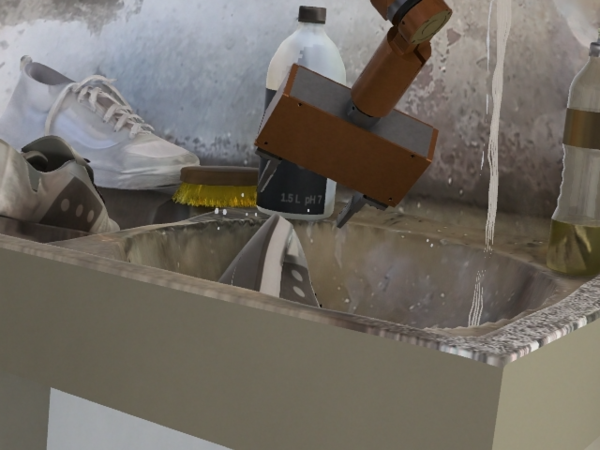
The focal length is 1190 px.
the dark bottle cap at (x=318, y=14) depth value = 4.5 feet.
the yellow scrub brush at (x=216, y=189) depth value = 4.7 feet.
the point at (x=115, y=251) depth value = 3.8 feet.
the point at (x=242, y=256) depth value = 4.2 feet.
